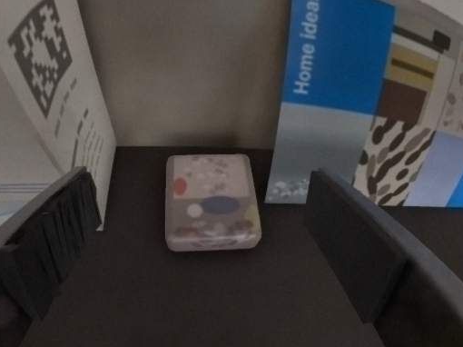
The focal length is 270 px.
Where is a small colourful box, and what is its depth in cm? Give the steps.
Location: (218, 199)
Edge pixels: (165, 203), (256, 200)
Apparent span = √((256 − 165)² + (203 − 200)²) = 91 px
Real span ≈ 5.3 cm
Distance = focal length × real span ÷ apparent span = 270 × 5.3 ÷ 91 = 15.7 cm
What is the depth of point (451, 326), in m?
0.03
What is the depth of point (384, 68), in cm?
11.4
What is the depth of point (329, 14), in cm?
10.0
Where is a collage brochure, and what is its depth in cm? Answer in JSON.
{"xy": [382, 77], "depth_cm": 11.7}
